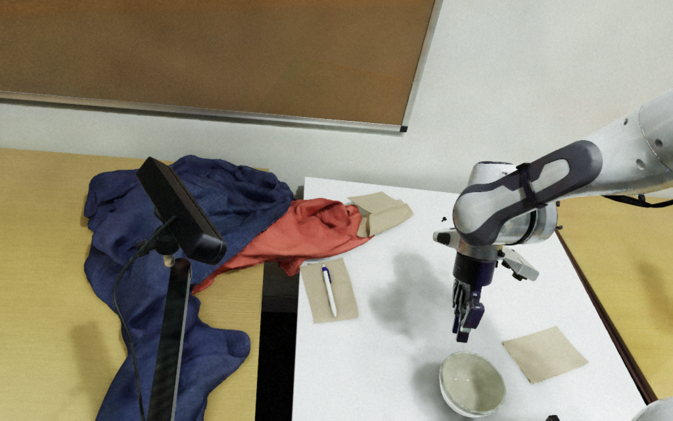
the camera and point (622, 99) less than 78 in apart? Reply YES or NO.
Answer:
YES
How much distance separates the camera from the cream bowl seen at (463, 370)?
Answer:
38.5 in
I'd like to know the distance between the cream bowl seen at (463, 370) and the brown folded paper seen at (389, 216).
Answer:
18.1 in
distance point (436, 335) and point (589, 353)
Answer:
14.4 in
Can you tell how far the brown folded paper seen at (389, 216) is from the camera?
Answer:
50.9 in
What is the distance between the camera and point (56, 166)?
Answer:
50.3 in
